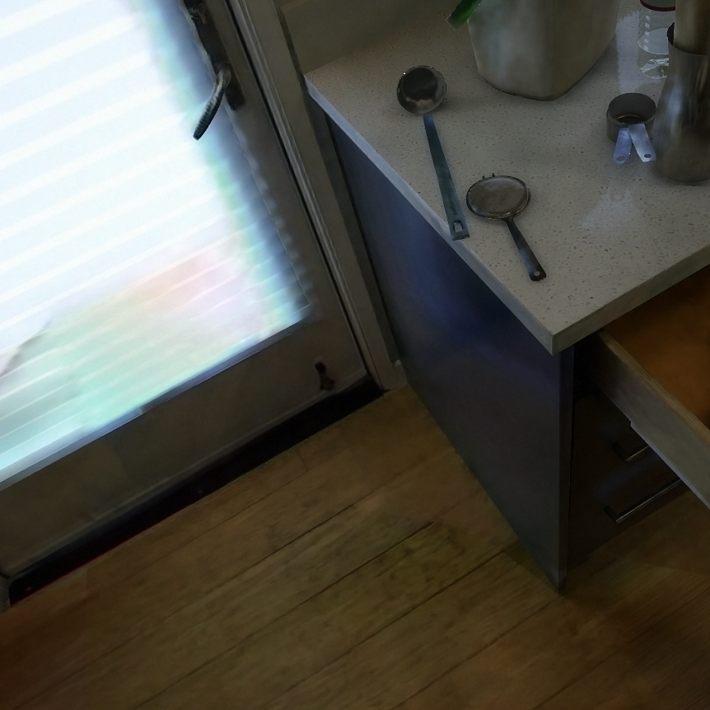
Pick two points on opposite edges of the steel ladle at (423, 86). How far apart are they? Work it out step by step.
Actual span ≈ 6.7 cm
Edge pixels: (403, 107), (439, 71)
Span in pixels = √((439 − 403)² + (107 − 71)²) = 51 px
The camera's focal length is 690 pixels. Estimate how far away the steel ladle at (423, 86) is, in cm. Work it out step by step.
Distance = focal length × actual span ÷ span in pixels = 690 × 6.7 ÷ 51 = 90.6 cm
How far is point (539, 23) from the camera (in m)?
0.810
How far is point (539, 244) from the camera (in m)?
0.760
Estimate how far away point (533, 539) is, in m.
1.352
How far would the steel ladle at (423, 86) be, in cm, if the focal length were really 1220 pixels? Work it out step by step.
Distance = focal length × actual span ÷ span in pixels = 1220 × 6.7 ÷ 51 = 160.3 cm
